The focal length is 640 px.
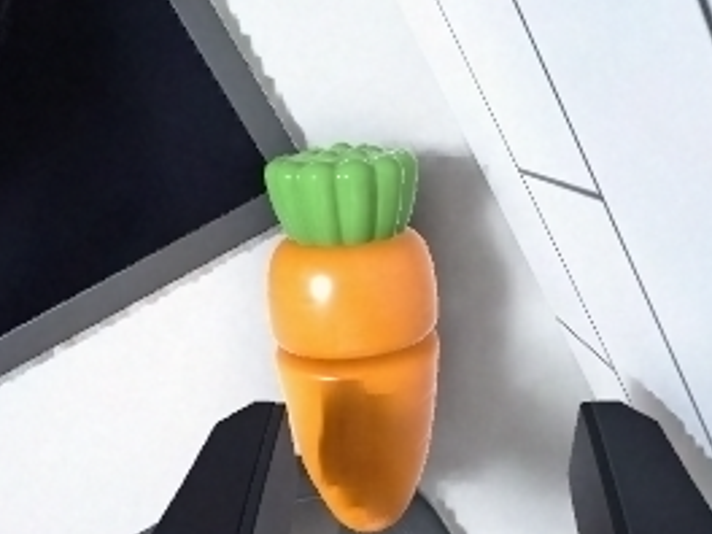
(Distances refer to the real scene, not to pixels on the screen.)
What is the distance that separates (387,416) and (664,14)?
100 millimetres

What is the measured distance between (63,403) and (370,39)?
0.113 m

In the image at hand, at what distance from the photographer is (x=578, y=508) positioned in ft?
0.366

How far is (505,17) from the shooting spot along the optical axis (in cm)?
8.3

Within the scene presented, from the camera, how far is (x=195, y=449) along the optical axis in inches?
6.67

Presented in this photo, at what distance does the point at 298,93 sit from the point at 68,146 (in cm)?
5.0

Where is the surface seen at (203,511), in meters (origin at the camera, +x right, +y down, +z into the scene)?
(-0.021, 0.035, 0.098)

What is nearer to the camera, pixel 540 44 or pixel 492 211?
pixel 540 44

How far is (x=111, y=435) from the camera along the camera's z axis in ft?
0.549

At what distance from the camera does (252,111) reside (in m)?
0.145

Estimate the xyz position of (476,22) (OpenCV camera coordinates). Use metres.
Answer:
(0.020, -0.039, 0.096)

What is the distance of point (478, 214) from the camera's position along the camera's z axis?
0.158 metres

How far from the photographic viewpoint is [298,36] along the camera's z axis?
0.145 meters

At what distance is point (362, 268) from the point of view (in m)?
0.123

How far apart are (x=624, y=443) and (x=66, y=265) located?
0.122 meters
